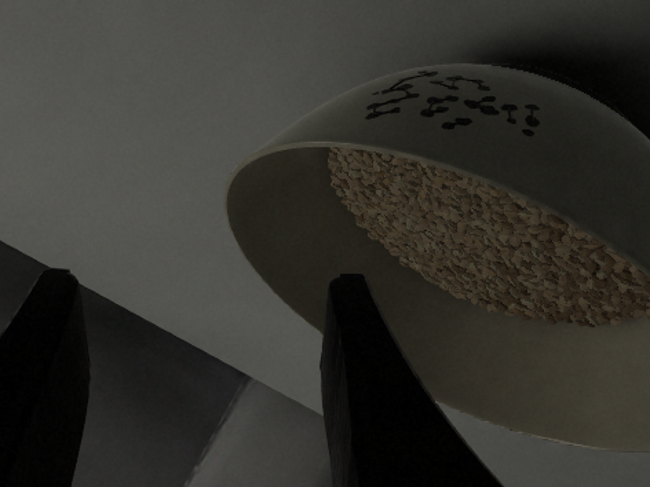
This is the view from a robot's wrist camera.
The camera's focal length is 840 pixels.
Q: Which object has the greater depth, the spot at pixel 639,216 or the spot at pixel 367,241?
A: The spot at pixel 367,241 is the farther one.
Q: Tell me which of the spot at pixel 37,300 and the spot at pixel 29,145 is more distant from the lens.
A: The spot at pixel 29,145 is farther.
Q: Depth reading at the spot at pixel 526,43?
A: Roughly 20.6 centimetres.
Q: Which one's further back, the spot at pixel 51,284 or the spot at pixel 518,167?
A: The spot at pixel 518,167 is more distant.
